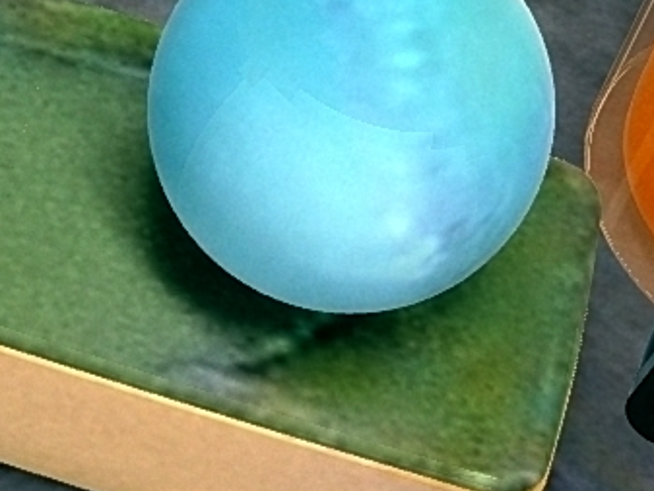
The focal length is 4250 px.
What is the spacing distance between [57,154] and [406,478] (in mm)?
75

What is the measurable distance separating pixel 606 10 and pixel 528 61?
131mm

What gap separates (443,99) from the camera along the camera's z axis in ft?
2.01

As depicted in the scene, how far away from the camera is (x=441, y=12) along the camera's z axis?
617mm

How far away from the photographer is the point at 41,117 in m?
0.66

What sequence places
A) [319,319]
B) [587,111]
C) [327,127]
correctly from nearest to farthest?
[327,127], [319,319], [587,111]

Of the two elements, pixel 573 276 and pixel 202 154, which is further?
pixel 573 276

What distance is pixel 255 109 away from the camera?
2.014 feet

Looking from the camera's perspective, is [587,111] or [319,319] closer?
[319,319]

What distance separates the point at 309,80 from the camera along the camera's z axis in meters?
0.61

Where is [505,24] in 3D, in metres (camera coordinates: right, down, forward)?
(0.026, -0.032, 0.624)

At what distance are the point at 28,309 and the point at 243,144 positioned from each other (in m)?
0.05

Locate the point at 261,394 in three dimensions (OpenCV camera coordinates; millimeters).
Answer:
(-10, 22, 638)

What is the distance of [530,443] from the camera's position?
0.65 metres

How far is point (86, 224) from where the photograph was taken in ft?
2.13

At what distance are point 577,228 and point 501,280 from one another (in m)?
0.02

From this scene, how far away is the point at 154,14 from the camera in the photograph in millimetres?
725
